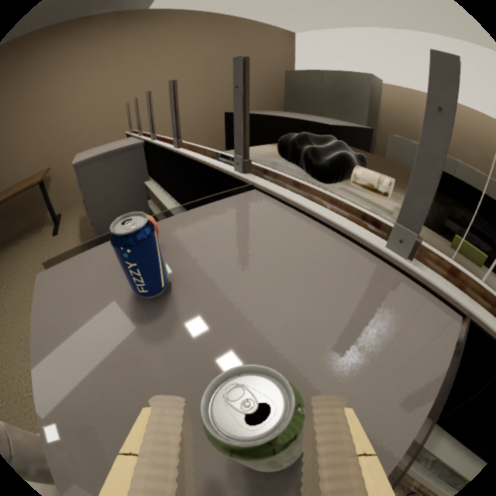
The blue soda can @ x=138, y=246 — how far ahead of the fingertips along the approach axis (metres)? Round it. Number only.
0.16
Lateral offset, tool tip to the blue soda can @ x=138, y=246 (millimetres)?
136 to the left
